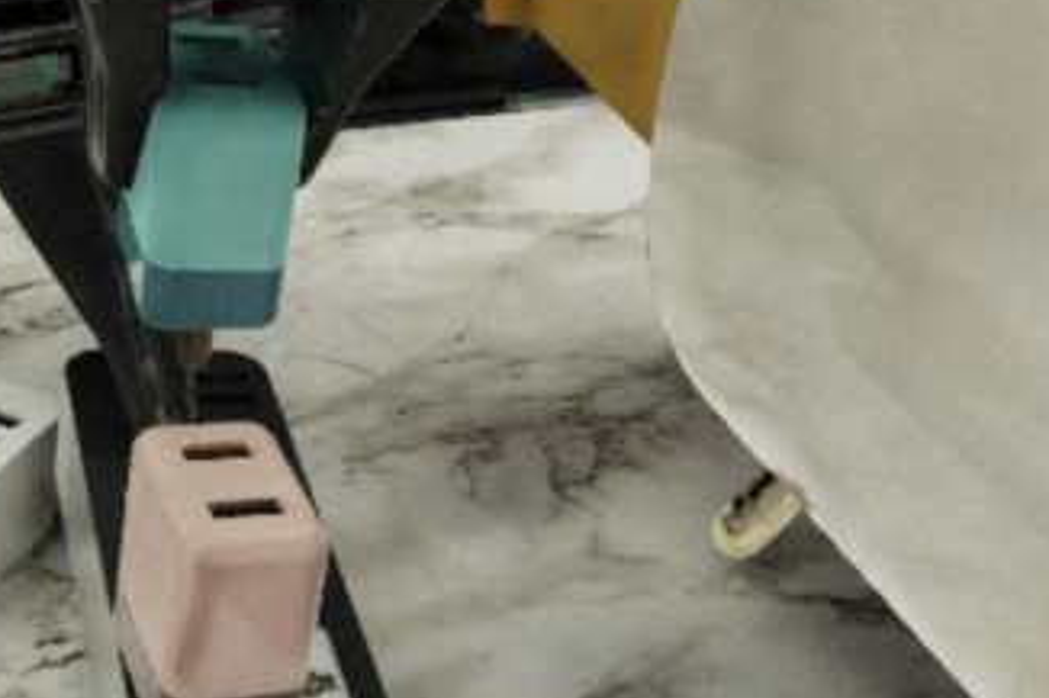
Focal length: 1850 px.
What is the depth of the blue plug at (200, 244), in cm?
35.3
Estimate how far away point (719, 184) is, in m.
0.39
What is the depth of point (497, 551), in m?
0.46
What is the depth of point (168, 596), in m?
0.31
